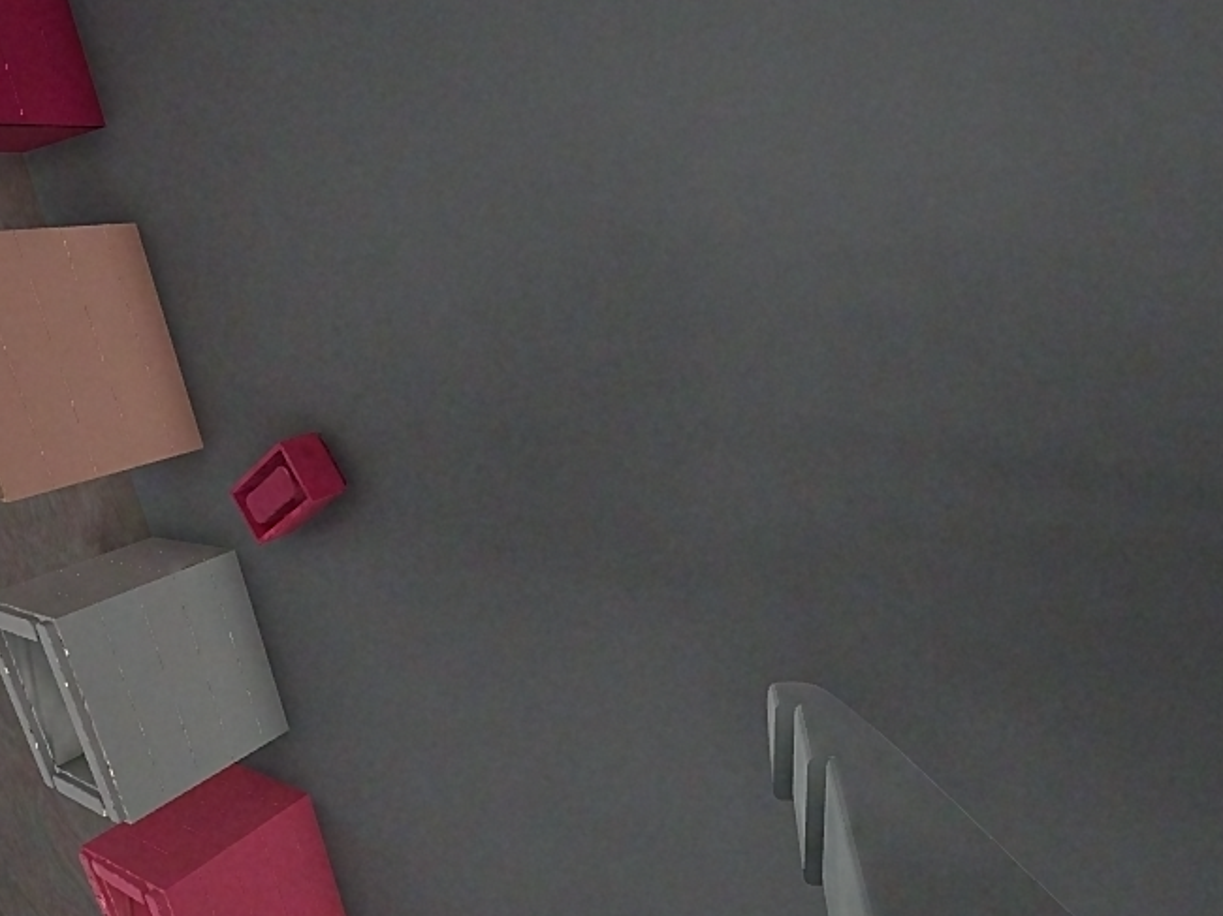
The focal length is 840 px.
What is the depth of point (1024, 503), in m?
0.123
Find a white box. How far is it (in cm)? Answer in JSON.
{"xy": [95, 651], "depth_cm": 21.9}
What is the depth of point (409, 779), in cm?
23.8
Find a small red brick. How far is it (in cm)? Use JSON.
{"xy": [294, 486], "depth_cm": 20.1}
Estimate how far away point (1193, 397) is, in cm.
10.7
